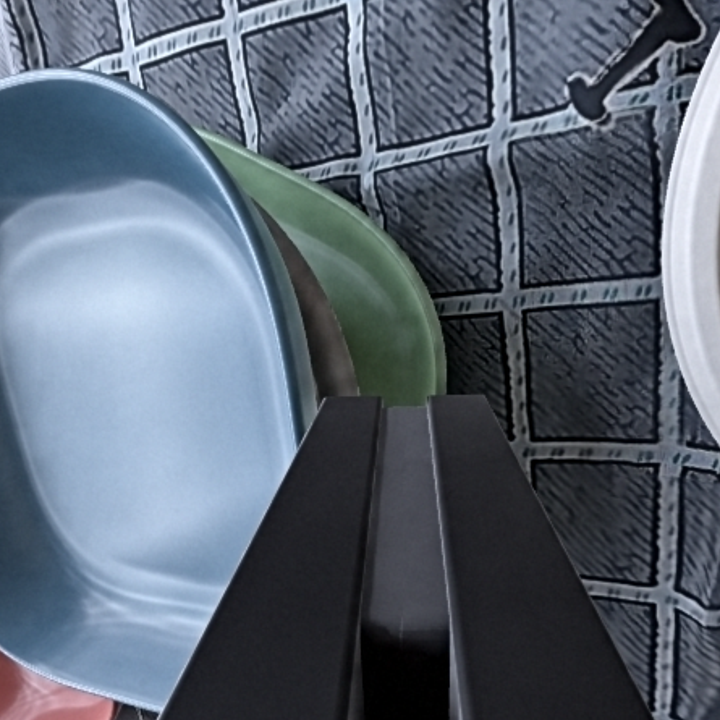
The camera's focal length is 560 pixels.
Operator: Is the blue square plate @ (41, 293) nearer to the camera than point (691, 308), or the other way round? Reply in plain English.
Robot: Point (691, 308), by the look of it.
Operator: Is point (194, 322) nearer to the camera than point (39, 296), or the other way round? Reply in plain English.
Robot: Point (194, 322), by the look of it.
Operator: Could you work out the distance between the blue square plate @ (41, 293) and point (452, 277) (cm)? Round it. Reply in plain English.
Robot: Just about 11cm.
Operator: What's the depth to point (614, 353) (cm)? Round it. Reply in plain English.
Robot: 15cm from the camera.
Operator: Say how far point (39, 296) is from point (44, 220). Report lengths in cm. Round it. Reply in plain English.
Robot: Estimated: 2cm.
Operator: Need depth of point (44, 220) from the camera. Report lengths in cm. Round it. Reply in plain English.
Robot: 16cm.
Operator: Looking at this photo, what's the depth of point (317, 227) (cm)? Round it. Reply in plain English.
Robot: Estimated at 18cm.
